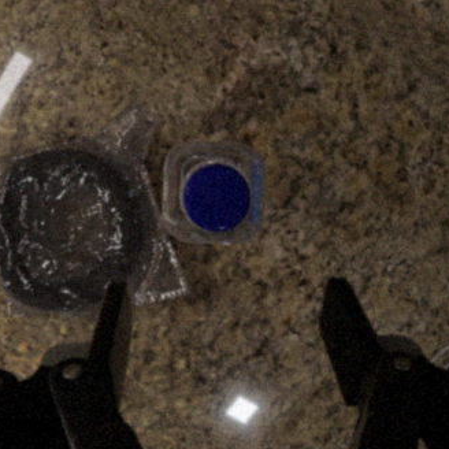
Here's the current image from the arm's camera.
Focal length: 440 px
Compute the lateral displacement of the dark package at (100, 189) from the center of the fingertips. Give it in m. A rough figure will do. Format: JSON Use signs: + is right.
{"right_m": -0.08}
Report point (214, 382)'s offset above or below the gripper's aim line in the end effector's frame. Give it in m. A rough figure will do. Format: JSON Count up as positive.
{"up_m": -0.22}
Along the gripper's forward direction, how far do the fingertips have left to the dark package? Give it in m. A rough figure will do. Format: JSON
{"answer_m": 0.20}
